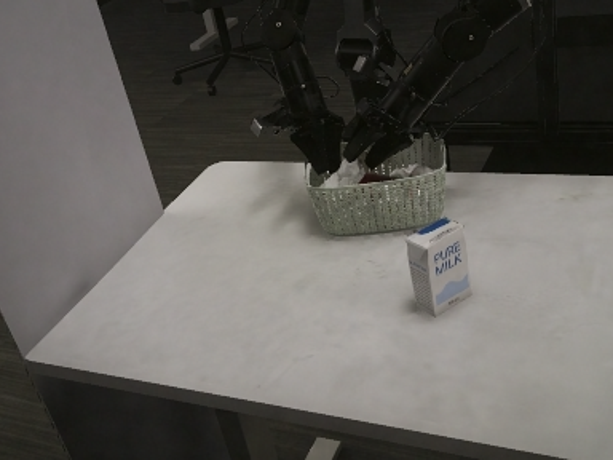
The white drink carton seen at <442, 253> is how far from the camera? roughly 98 centimeters
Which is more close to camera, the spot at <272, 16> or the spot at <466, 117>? the spot at <272, 16>
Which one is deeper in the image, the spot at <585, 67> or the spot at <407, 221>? the spot at <585, 67>
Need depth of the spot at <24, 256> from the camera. roughly 110 centimeters
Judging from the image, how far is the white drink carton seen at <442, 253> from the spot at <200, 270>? roughly 41 centimeters
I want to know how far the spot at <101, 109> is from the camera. roughly 124 centimeters
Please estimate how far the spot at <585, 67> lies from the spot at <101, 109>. roughly 96 centimeters
